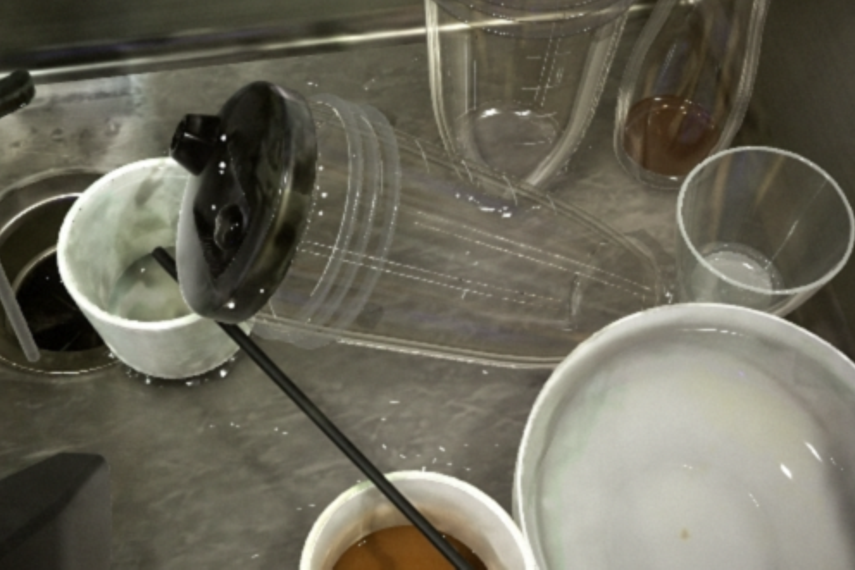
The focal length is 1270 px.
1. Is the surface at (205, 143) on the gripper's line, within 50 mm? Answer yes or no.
no
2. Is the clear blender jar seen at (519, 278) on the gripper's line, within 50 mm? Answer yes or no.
no
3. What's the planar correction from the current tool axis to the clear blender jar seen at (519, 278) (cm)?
It's 3.7 cm to the right and 10.3 cm down.
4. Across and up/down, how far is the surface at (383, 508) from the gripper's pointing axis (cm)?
The alignment correction needed for the surface at (383, 508) in the gripper frame is 1.7 cm to the left and 19.5 cm down.
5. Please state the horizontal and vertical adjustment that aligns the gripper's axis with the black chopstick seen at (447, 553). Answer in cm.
To center the black chopstick seen at (447, 553) on the tool axis, the gripper moves 0.8 cm to the right and 19.2 cm down.
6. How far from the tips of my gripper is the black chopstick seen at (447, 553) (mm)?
379 mm, roughly.
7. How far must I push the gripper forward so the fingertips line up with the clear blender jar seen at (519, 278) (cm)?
About 39.2 cm.
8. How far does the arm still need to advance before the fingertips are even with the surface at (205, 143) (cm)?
That'd be 39.8 cm.
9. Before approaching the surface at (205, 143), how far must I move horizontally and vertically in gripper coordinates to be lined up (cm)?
Aligning the claw with the surface at (205, 143) in the end effector's frame takes 8.9 cm to the left and 5.1 cm down.
